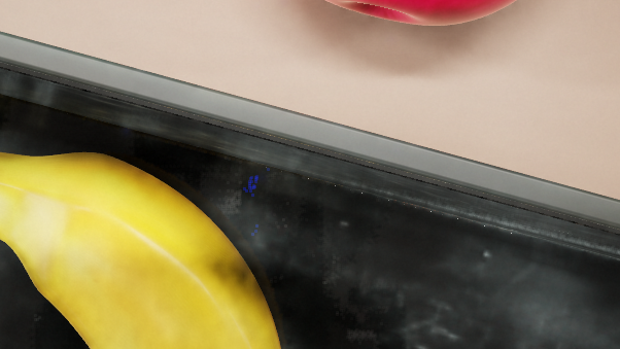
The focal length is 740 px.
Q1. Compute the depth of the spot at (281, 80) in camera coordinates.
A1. 195mm

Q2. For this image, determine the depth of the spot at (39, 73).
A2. 91mm

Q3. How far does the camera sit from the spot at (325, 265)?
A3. 195mm

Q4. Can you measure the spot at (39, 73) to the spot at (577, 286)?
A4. 155mm

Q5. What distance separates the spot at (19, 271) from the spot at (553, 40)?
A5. 152mm

